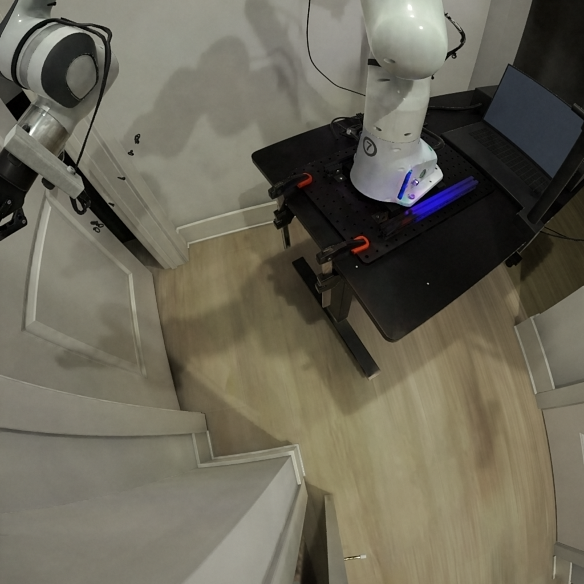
what's the real distance the surface at (482, 40) to the door at (334, 578)
[a] 417.8 cm [b] 109.4 cm [c] 171.0 cm [d] 267.3 cm
c
Of the door at (334, 578) and the surface at (482, 40), which sits deeper in the scene?
[a] the surface at (482, 40) [b] the door at (334, 578)
a
Report the depth value at the surface at (106, 142).
[a] 75.7 cm [b] 179.7 cm [c] 49.2 cm [d] 116.7 cm
a
